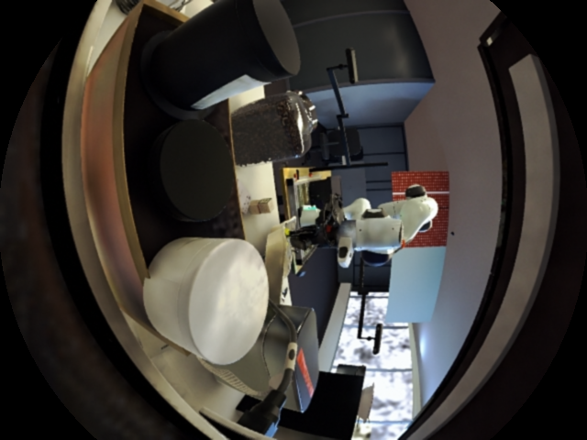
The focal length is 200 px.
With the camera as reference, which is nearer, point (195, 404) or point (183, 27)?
point (183, 27)

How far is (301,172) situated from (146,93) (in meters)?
1.240

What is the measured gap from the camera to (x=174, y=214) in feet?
0.365

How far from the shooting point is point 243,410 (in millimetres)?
380

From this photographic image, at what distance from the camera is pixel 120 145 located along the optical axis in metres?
0.075

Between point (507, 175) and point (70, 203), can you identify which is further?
point (507, 175)

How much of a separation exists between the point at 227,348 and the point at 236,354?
0.037ft

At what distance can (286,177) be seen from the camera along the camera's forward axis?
3.560 feet

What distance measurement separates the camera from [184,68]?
0.079 m

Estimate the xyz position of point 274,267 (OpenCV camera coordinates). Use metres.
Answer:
(-0.042, 0.104, 0.439)

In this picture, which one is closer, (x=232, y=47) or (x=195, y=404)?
(x=232, y=47)

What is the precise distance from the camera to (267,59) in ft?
0.254

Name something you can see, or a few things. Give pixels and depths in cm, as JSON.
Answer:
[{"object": "jar", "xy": [262, 134], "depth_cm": 39.6}, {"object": "short white cylinder", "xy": [207, 298], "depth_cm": 8.7}, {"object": "black disc", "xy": [192, 150], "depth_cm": 11.3}, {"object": "cable", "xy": [264, 412], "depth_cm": 10.8}, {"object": "black cylinder", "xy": [190, 76], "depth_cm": 8.4}]

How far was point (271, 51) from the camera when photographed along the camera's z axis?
73 millimetres

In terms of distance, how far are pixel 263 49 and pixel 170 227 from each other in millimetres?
115

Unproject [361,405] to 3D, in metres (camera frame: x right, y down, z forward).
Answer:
(0.205, 0.557, 0.404)

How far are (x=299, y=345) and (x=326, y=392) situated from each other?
36.5cm

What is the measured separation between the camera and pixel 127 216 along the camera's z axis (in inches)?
3.35
